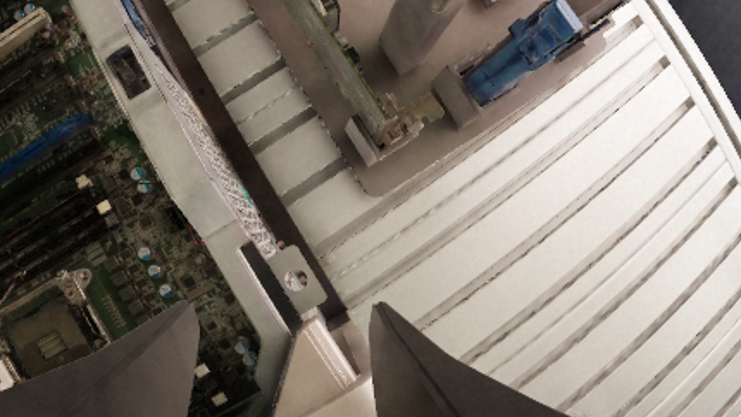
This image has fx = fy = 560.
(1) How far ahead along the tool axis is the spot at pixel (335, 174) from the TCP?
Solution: 214 millimetres
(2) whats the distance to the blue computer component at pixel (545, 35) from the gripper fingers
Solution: 176 millimetres
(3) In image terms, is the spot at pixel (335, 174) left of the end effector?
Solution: No
